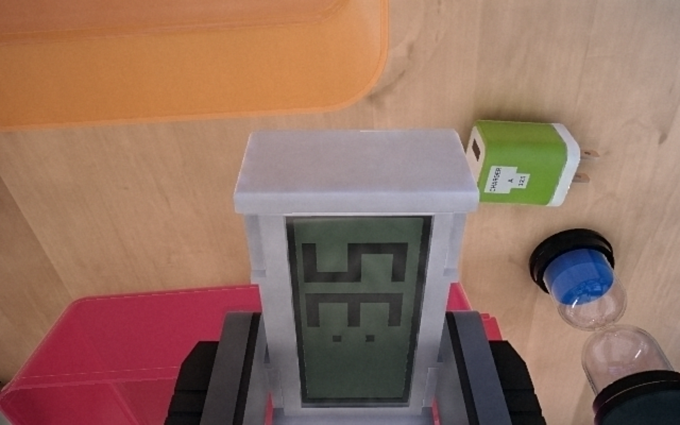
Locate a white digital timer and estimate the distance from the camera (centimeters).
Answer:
(351, 340), 9.4 centimeters

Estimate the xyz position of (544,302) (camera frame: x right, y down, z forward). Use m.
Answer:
(0.127, 0.056, 0.323)

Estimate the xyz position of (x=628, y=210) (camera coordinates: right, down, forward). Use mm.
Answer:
(155, -1, 279)

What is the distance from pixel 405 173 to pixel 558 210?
23.2 centimetres

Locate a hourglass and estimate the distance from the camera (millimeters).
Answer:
[623, 352], 229 millimeters

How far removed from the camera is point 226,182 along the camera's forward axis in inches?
10.46

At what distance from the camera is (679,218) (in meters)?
0.283

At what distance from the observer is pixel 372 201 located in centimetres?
7.1

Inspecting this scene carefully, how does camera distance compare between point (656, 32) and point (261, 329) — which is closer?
point (261, 329)

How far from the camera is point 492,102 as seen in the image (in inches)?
9.45

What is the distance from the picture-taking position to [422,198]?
0.231ft

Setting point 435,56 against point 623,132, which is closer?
point 435,56

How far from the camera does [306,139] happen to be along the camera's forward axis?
8.1cm

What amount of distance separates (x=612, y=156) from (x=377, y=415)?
209mm

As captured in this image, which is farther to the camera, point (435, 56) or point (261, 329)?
point (435, 56)

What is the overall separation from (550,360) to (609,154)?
165mm

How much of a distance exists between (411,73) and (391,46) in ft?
0.052

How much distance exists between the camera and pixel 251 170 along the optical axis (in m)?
0.074

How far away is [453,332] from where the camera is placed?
9.4cm
